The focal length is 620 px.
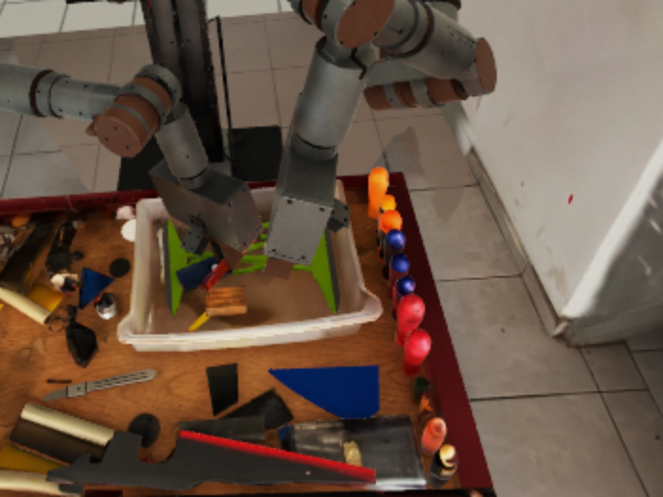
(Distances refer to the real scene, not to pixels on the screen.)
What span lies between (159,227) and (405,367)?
426 mm

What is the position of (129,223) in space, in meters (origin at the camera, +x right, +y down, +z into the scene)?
(-0.332, -0.035, 0.997)

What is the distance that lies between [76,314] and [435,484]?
1.708 ft

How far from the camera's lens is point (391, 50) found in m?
0.567

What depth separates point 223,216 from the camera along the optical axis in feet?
2.415

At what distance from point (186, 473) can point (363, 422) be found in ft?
0.729

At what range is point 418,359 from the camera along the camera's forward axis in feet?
2.766

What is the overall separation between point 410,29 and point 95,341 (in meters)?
0.616

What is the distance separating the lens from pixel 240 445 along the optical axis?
795mm

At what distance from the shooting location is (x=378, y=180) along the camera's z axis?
37.58 inches

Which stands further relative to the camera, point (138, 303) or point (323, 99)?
point (138, 303)

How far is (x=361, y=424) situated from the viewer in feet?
2.701

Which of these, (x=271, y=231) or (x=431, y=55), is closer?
(x=271, y=231)

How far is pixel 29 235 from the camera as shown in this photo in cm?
95.3

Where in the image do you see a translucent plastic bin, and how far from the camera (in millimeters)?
(148,325), 901 millimeters

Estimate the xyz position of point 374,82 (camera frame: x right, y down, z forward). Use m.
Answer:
(0.052, -0.197, 0.744)

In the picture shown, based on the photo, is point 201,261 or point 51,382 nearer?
point 51,382

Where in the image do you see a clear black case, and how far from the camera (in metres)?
[397, 458], 0.805 metres

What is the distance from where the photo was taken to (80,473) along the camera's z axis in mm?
768
